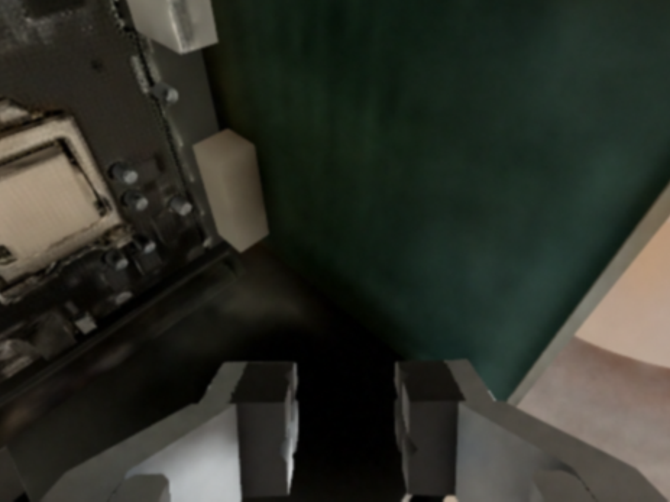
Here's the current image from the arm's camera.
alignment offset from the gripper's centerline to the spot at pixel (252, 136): 0.041 meters to the left and 0.060 meters up.
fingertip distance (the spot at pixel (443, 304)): 0.072 meters.
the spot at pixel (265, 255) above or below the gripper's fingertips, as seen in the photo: Above.
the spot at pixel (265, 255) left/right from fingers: 0.045 meters to the left.
